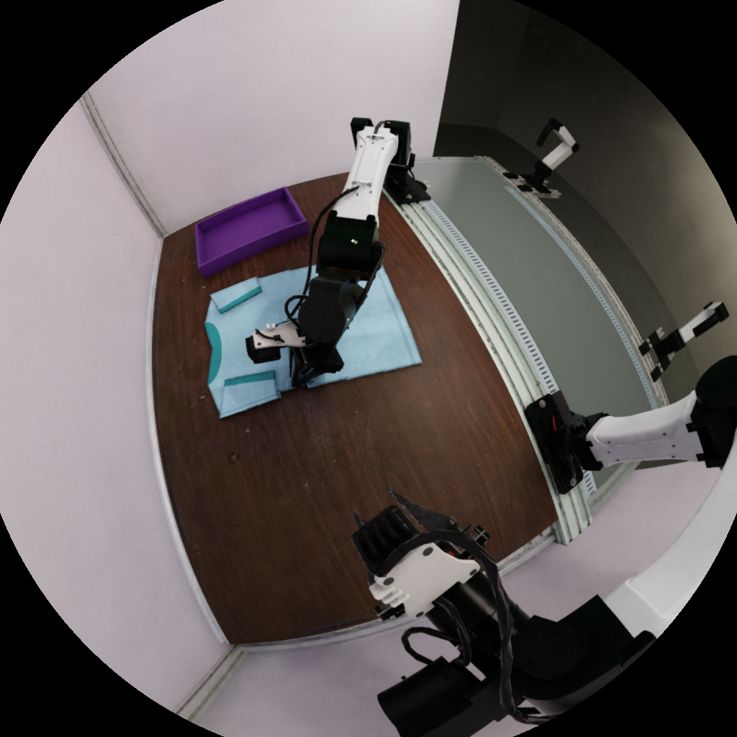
The straight-line distance between the box seen at (265, 214) and point (326, 623) is 0.97 m.
The estimated depth of the box seen at (265, 214) from the camera is 0.65 m.
Comparing point (449, 440) and point (335, 191), the smaller distance from the camera belongs to point (449, 440).
From the viewpoint of this photo, point (355, 499) is 0.42 m away.
From the viewpoint, point (595, 424) is farther than point (658, 417) by approximately 0.12 m.
The depth of point (326, 623) is 0.33 m.
Point (610, 534) lies at roughly 0.30 m from the camera.
